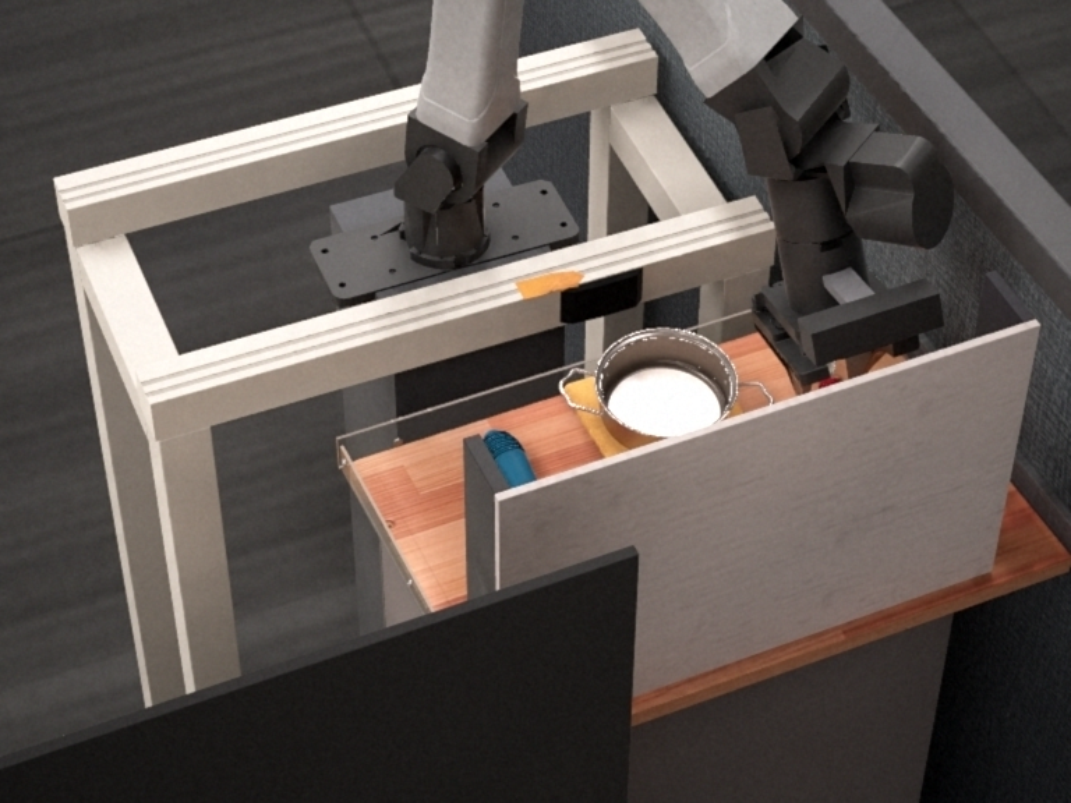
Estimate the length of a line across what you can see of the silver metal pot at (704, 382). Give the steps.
Actual size ≈ 11.6 cm
Edge pixels: (577, 409), (730, 359)
Apparent size = √((730 − 577)² + (409 − 359)²) = 161 px
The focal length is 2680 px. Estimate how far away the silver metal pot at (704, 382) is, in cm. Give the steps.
Depth = focal length × actual size ÷ apparent size = 2680 × 11.6 ÷ 161 = 193.1 cm
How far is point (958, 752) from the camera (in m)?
2.117
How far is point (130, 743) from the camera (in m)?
1.337
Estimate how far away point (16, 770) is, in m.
1.314
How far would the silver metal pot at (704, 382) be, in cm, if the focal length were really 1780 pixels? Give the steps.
Depth = focal length × actual size ÷ apparent size = 1780 × 11.6 ÷ 161 = 128.2 cm
